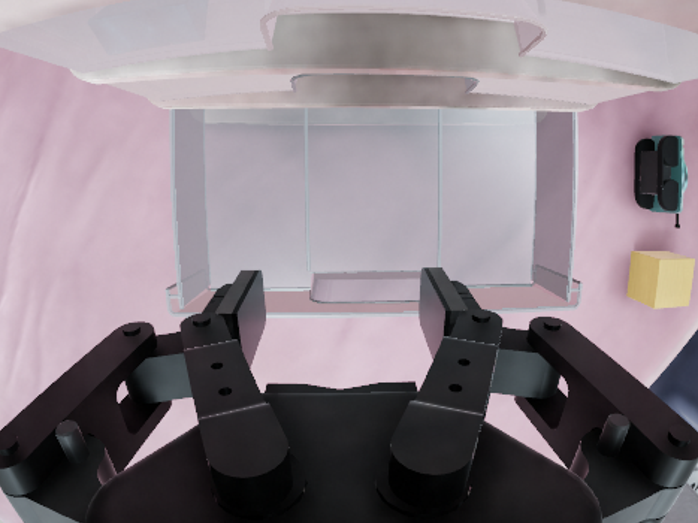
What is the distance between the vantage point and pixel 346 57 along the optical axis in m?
0.114

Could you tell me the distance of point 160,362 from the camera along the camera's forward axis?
102mm

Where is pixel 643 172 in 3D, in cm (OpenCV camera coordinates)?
(19.3, -5.9, 23.7)

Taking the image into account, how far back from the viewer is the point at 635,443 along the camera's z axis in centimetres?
6.4

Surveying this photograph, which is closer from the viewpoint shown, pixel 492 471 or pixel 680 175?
pixel 492 471

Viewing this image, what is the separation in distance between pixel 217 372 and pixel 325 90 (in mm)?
134

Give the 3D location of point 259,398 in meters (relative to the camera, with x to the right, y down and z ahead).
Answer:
(-0.016, 0.024, 0.072)

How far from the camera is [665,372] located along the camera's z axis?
0.452 meters

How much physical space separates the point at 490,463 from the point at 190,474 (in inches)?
1.91

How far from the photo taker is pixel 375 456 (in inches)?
2.61

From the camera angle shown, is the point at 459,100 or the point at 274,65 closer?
the point at 274,65

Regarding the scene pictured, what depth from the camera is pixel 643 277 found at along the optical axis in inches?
9.59

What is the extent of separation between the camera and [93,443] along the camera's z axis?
0.073 metres

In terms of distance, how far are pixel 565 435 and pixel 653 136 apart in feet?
0.821

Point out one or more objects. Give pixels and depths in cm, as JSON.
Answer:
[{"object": "yellow block", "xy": [656, 292], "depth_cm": 22.9}]

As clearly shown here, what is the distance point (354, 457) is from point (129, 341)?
0.215 ft

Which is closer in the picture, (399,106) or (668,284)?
(399,106)

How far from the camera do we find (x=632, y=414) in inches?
2.69
